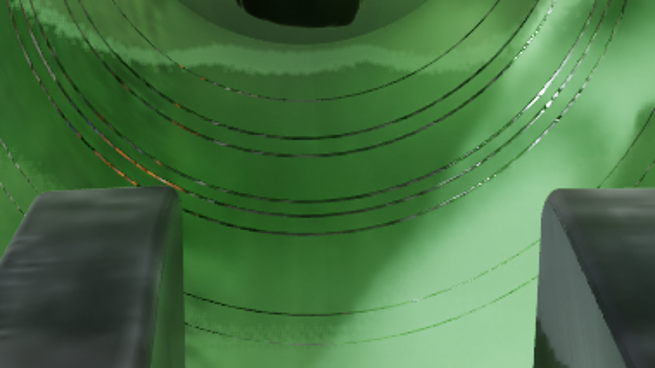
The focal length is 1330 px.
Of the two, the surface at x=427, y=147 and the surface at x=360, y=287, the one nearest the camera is the surface at x=360, y=287.
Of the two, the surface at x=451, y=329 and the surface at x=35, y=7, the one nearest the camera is the surface at x=451, y=329.
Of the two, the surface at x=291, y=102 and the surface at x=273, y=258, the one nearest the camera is the surface at x=273, y=258.
